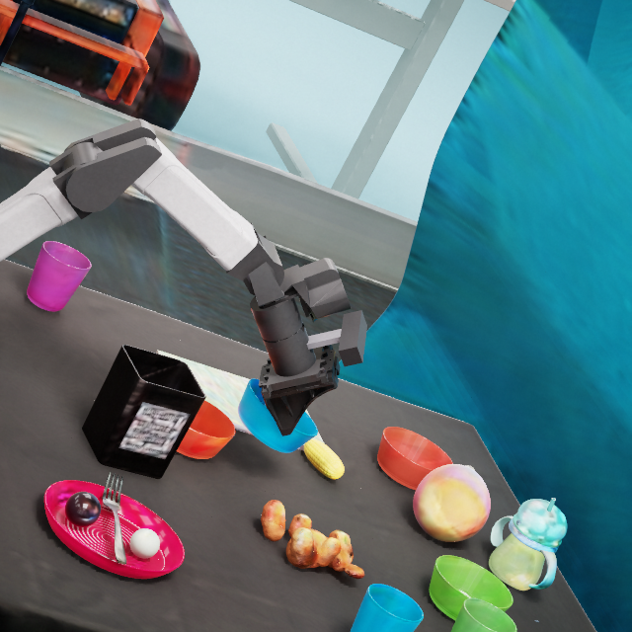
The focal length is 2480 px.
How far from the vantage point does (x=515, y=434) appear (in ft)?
12.64

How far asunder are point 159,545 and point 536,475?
938mm

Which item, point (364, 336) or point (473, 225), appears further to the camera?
point (473, 225)

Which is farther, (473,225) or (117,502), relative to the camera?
(473,225)

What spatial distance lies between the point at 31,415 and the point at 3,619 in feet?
1.69

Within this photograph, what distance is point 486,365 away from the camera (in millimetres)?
3988

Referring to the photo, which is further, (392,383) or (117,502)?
(392,383)

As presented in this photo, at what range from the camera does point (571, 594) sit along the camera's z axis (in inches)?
139.45

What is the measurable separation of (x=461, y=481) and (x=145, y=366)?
49.9cm

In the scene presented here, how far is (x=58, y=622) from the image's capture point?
2.77 m

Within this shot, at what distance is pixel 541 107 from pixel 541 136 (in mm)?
59

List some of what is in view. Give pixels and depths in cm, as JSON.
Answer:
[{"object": "black bin", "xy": [154, 390], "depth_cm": 314.6}, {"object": "sippy cup", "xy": [517, 565], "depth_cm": 344.4}]

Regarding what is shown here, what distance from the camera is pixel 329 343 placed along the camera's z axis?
320.6cm

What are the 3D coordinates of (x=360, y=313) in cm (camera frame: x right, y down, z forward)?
(5.9, -0.3, 323.4)

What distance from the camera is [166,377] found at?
3.26 meters

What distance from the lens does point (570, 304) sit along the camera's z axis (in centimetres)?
372.4

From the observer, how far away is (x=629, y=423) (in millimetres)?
3486

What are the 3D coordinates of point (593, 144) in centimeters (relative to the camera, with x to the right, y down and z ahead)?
(42.6, -26.3, 380.5)
